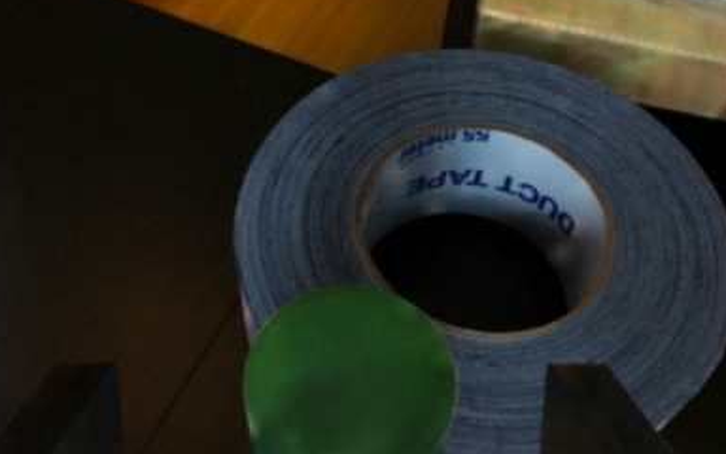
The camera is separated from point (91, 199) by 12.0 in.
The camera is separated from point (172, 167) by 12.4 in.
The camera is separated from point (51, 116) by 12.9 in.
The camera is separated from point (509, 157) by 11.0 in.
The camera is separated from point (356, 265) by 9.3 in.
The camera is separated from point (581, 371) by 3.9 in.
